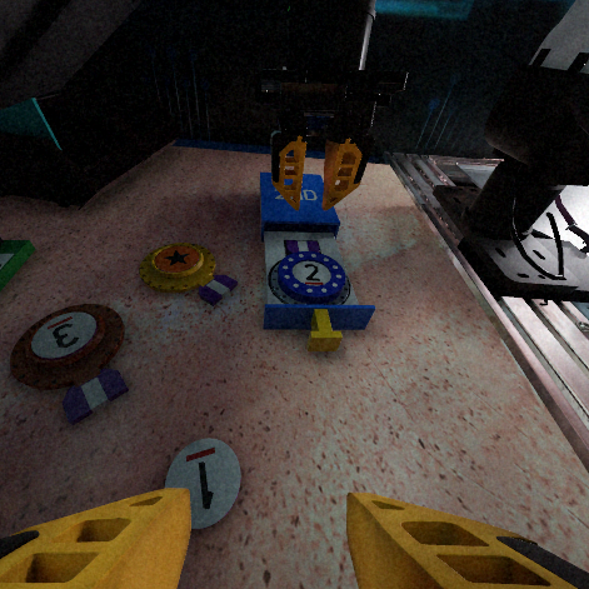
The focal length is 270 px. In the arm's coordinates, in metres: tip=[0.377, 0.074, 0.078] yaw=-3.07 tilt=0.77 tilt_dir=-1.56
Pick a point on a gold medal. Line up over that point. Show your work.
Gold medal: pixel (214, 295)
Going straight down, the gripper lands at: (256, 533)
Gap right in the image ≈ -0.043 m
Gap up in the image ≈ 0.154 m
Image right, in the arm's axes = (cos(yaw), sin(yaw)) = (cos(-3.07), sin(-3.07)) = (-0.997, -0.072)
Image up, in the arm's axes = (-sin(yaw), cos(yaw)) = (0.072, -0.997)
Move = gap right · image right + gap up · image up = -0.043 · (-0.997, -0.072) + 0.154 · (0.072, -0.997) = (0.054, -0.150) m
New position = tip + move = (0.377, 0.074) + (0.054, -0.150) = (0.431, -0.076) m
Distance to move = √(0.054² + (-0.150)²) = 0.159 m
Lined up to begin with (within 0.02 m)? 0.159 ≥ 0.02, so no
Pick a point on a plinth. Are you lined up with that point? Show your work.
Plinth: pixel (6, 266)
Going straight down, the gripper lands at: (256, 533)
Gap right in the image ≈ -0.229 m
Gap up in the image ≈ 0.175 m
Image right, in the arm's axes = (cos(yaw), sin(yaw)) = (cos(-3.07), sin(-3.07)) = (-0.997, -0.072)
Image up, in the arm's axes = (-sin(yaw), cos(yaw)) = (0.072, -0.997)
Move = gap right · image right + gap up · image up = -0.229 · (-0.997, -0.072) + 0.175 · (0.072, -0.997) = (0.241, -0.158) m
New position = tip + move = (0.377, 0.074) + (0.241, -0.158) = (0.618, -0.084) m
Distance to move = √(0.241² + (-0.158)²) = 0.288 m
Lined up (within 0.02 m)? 0.288 ≥ 0.02, so no
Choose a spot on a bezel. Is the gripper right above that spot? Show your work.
Bezel: pixel (334, 288)
Going straight down, the gripper lands at: (256, 533)
Gap right in the image ≈ 0.060 m
Gap up in the image ≈ 0.152 m
Image right, in the arm's axes = (cos(yaw), sin(yaw)) = (cos(-3.07), sin(-3.07)) = (-0.997, -0.072)
Image up, in the arm's axes = (-sin(yaw), cos(yaw)) = (0.072, -0.997)
Move = gap right · image right + gap up · image up = 0.060 · (-0.997, -0.072) + 0.152 · (0.072, -0.997) = (-0.049, -0.156) m
New position = tip + move = (0.377, 0.074) + (-0.049, -0.156) = (0.328, -0.082) m
Distance to move = √((-0.049)² + (-0.156)²) = 0.164 m
Lined up (within 0.02 m)? 0.164 ≥ 0.02, so no
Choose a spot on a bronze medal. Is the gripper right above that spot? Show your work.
Bronze medal: pixel (88, 382)
Going straight down, the gripper lands at: (256, 533)
Gap right in the image ≈ -0.113 m
Gap up in the image ≈ 0.073 m
Image right, in the arm's axes = (cos(yaw), sin(yaw)) = (cos(-3.07), sin(-3.07)) = (-0.997, -0.072)
Image up, in the arm's axes = (-sin(yaw), cos(yaw)) = (0.072, -0.997)
Move = gap right · image right + gap up · image up = -0.113 · (-0.997, -0.072) + 0.073 · (0.072, -0.997) = (0.118, -0.065) m
New position = tip + move = (0.377, 0.074) + (0.118, -0.065) = (0.495, 0.009) m
Distance to move = √(0.118² + (-0.065)²) = 0.135 m
Lined up (within 0.02 m)? 0.135 ≥ 0.02, so no
